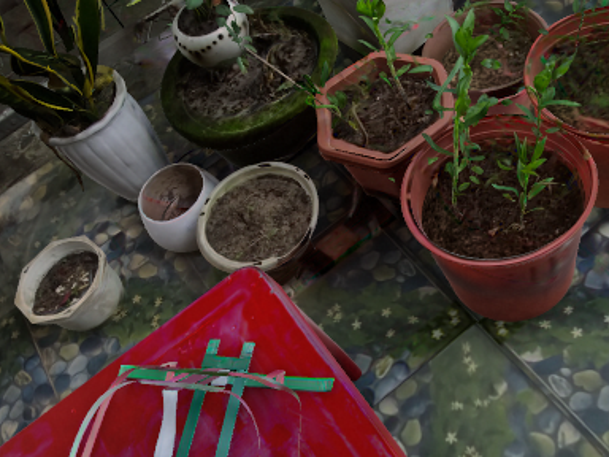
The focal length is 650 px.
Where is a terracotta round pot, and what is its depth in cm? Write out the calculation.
Pixel: (543, 268)
Edges: (425, 148), (597, 192)
Apparent size = √((597 - 425)² + (192 - 148)²) = 178 px
Physical size ≈ 33.0 cm
Depth = focal length × physical size / apparent size = 650 × 33.0 / 178 = 120.5 cm
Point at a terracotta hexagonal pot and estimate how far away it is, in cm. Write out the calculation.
Pixel: (362, 140)
Edges: (317, 130), (423, 57)
Apparent size = √((423 - 317)² + (130 - 57)²) = 129 px
Physical size ≈ 26.0 cm
Depth = focal length × physical size / apparent size = 650 × 26.0 / 129 = 131.0 cm
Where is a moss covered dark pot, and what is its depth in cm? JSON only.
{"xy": [186, 80], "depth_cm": 150.2}
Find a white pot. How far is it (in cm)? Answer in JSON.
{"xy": [99, 121], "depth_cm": 138.7}
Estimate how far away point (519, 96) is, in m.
1.374
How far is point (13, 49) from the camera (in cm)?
114.7
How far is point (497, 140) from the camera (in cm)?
125.3
